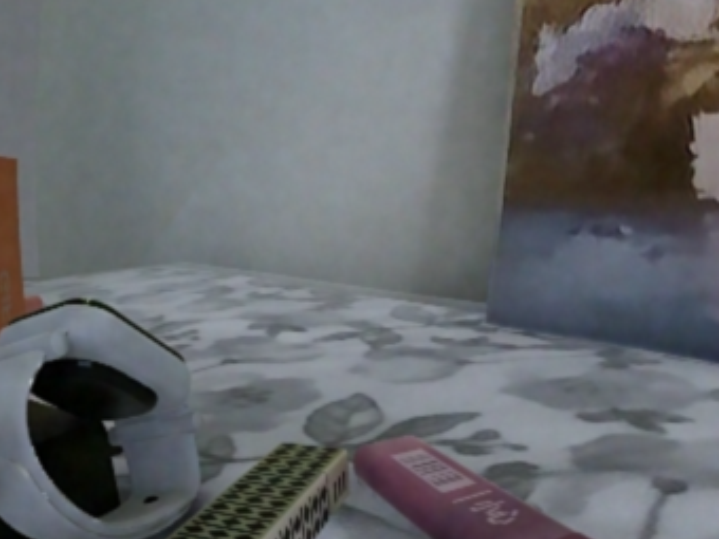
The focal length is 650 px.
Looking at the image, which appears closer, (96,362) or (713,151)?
(96,362)

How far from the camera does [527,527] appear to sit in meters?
0.115

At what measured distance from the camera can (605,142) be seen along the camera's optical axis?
1.019 ft

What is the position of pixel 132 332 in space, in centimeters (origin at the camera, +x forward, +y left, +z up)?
(12.7, 4.7, -1.2)

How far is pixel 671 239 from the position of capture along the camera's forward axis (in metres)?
0.280

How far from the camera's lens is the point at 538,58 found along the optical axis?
1.139 feet

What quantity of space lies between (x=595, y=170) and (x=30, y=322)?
0.277 meters

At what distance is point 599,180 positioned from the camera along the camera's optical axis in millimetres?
313

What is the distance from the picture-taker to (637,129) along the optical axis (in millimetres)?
297

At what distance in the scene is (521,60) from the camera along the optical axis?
35.7 cm

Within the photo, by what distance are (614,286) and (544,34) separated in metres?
0.152

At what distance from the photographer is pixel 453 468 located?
0.146 m

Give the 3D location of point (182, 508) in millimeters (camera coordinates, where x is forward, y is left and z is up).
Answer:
(139, 42, -54)

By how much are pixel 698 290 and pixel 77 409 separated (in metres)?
0.257

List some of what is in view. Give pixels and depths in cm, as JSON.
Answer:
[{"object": "pink rectangular bar", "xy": [504, 533], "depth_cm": 11.4}, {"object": "white smartwatch", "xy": [34, 349], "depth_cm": 11.0}]

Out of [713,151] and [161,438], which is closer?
[161,438]

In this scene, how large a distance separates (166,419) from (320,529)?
0.148ft

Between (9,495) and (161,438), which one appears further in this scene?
(161,438)
